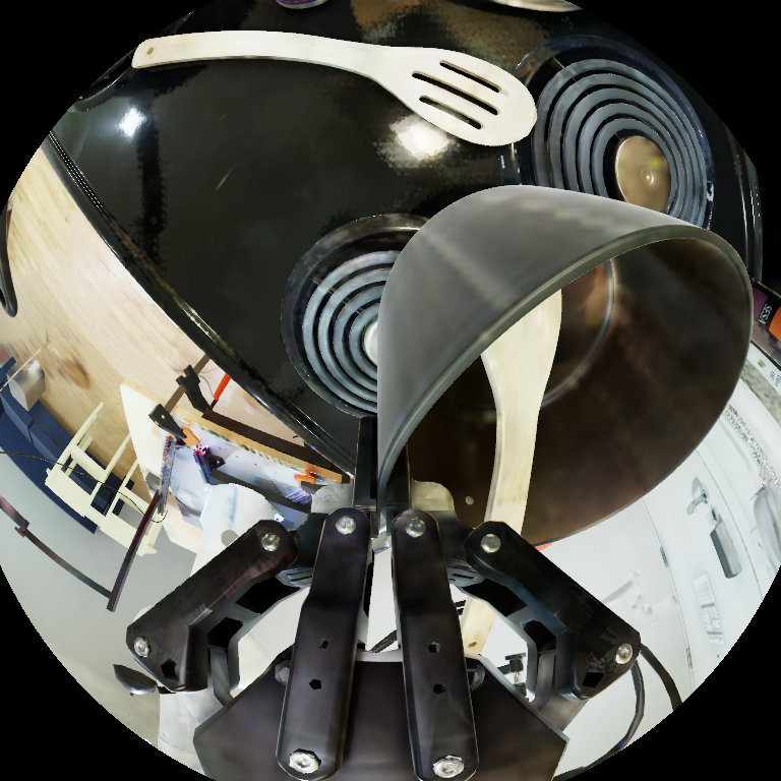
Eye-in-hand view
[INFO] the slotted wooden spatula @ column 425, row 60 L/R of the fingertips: right
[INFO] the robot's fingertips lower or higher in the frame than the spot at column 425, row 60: lower
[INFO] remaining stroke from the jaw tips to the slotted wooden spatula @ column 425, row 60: 11.4 cm
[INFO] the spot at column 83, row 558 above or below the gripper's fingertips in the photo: below
